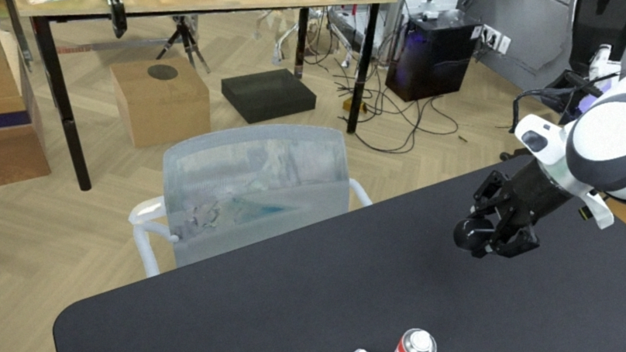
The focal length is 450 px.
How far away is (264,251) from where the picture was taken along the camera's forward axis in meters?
0.936

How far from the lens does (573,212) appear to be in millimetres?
1155

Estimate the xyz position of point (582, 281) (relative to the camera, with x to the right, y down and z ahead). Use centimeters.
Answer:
(61.2, 24.0, 96.8)

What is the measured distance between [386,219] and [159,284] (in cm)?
50.8

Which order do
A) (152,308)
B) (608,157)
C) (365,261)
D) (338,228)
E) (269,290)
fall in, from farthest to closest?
(338,228), (365,261), (269,290), (152,308), (608,157)

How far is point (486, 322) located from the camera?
859 mm

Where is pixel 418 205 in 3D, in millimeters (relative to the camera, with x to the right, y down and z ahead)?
(265, 75, 1101)

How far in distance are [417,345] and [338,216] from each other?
459 millimetres

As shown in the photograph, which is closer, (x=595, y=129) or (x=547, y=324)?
(x=595, y=129)

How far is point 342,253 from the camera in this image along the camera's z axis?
956 millimetres

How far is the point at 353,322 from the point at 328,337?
59 millimetres

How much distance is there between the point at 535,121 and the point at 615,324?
58.6 centimetres

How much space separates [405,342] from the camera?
2.051ft

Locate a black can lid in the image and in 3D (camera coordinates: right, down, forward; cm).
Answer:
[478, 228], at (25.7, 8.1, 67.5)

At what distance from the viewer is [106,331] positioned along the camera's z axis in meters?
0.769

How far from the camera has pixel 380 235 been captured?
3.309 feet

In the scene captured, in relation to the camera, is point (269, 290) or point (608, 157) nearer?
point (608, 157)

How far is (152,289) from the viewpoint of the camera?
2.755 feet
